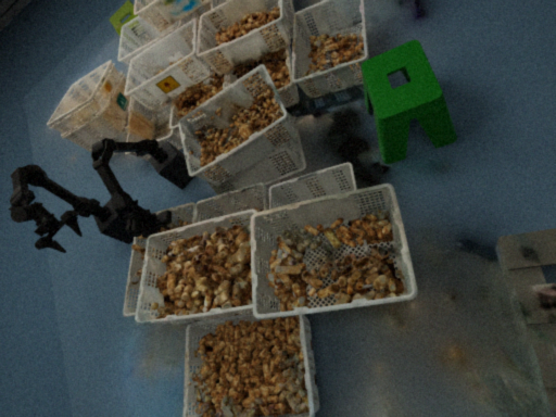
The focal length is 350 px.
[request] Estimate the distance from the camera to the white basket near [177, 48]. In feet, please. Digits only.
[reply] 6.7
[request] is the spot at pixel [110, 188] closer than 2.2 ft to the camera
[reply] No
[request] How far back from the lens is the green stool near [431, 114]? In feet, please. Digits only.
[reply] 4.0
